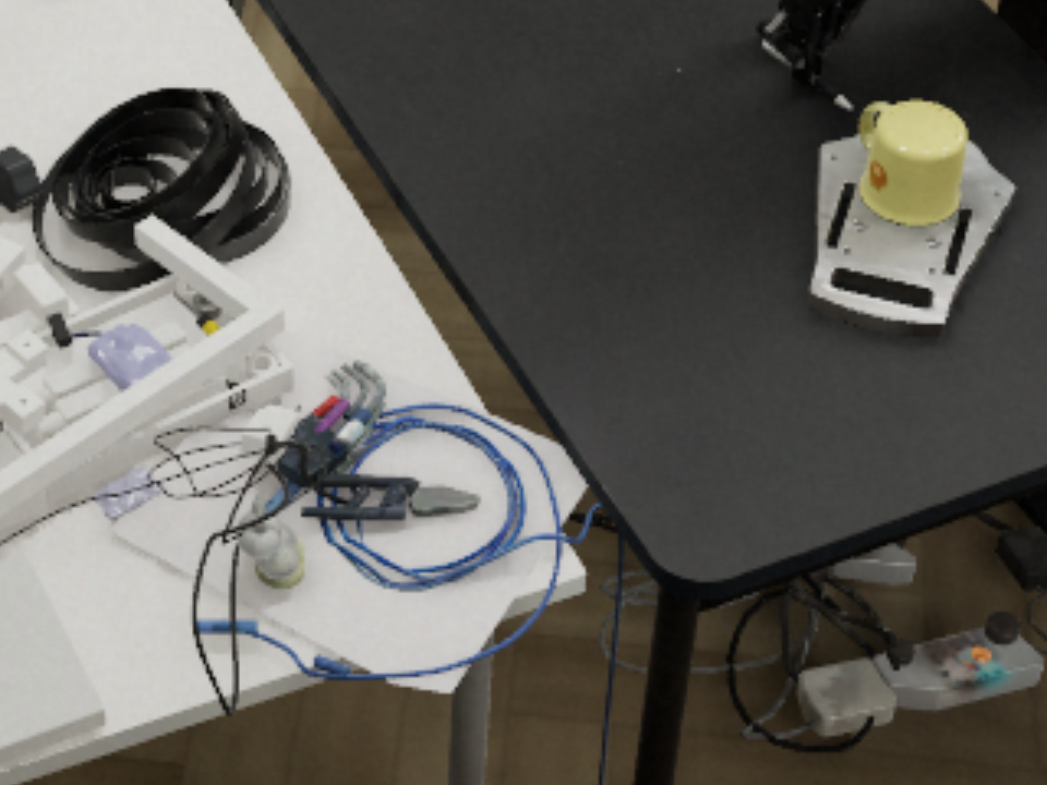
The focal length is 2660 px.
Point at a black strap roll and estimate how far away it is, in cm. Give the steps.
Position in the image: (142, 116)
Endpoints: (33, 221), (281, 150)
Apparent span = √((281 - 33)² + (221 - 150)²) = 258 px
Physical span ≈ 26.0 cm
Distance = focal length · physical span / apparent span = 2660 · 26.0 / 258 = 268.1 cm
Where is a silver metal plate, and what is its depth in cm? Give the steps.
Position in the image: (894, 256)
Endpoints: (814, 230), (987, 242)
Apparent span = √((987 - 814)² + (242 - 230)²) = 173 px
Physical span ≈ 16.3 cm
Distance = focal length · physical span / apparent span = 2660 · 16.3 / 173 = 250.6 cm
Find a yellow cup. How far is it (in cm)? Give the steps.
Position in the image: (924, 178)
Endpoints: (914, 102), (914, 225)
Apparent span = 225 - 102 = 123 px
Physical span ≈ 11.8 cm
Distance = focal length · physical span / apparent span = 2660 · 11.8 / 123 = 255.2 cm
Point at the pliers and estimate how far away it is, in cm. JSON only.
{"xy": [449, 498], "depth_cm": 235.2}
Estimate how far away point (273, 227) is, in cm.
261.1
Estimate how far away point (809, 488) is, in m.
2.337
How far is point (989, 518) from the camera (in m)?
3.262
